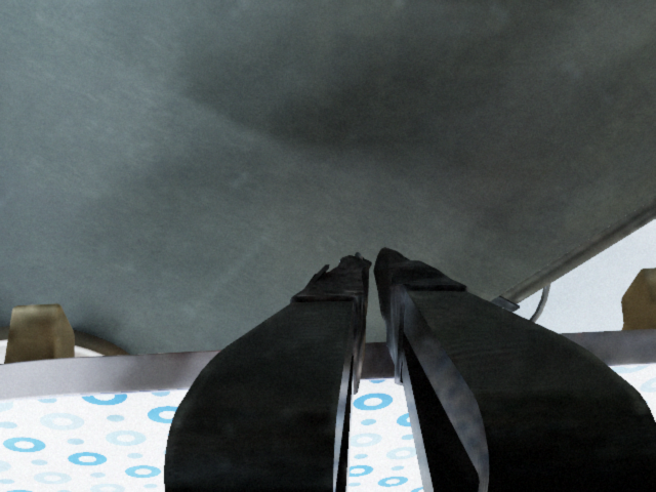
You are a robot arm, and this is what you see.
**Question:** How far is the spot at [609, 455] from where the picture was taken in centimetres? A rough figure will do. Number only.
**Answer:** 7

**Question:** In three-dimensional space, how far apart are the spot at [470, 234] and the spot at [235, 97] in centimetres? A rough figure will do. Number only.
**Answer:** 15

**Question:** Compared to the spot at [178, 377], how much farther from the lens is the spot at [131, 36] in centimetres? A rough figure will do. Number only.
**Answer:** 12

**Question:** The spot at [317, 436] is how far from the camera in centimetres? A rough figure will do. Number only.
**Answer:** 7

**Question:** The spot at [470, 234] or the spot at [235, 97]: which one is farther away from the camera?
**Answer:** spot at [470, 234]

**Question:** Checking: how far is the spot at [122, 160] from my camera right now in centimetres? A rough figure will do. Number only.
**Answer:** 30

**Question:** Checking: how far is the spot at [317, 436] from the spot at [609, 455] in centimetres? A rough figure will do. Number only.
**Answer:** 3

